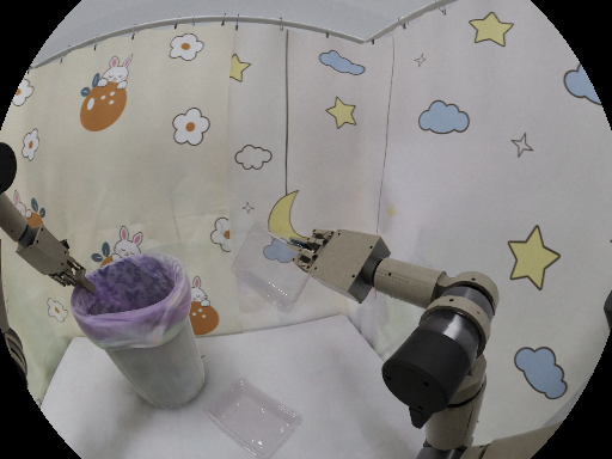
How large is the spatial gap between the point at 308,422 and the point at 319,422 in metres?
0.023

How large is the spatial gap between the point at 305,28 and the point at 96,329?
32.22 inches

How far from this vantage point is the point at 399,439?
0.281m

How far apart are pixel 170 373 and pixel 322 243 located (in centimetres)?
38.6

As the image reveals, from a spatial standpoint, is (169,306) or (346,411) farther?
(346,411)

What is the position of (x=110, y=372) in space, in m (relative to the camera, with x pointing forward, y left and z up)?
(0.346, 0.541, -0.395)

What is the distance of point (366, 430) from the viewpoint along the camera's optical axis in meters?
0.316

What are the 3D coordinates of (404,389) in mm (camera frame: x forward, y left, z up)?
(112, -67, -108)

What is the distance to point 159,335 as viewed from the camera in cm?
26.1

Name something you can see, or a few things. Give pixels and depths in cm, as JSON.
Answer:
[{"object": "trash can", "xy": [145, 324], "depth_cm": 24.3}]

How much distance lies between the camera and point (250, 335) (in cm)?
60.5

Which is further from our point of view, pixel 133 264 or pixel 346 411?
pixel 133 264

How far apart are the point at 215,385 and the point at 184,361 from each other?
0.457 ft

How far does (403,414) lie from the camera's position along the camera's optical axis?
0.342 m

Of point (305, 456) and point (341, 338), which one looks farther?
point (341, 338)

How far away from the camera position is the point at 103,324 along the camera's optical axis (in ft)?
0.671

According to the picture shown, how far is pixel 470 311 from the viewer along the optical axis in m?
0.119

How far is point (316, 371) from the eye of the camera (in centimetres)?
48.9
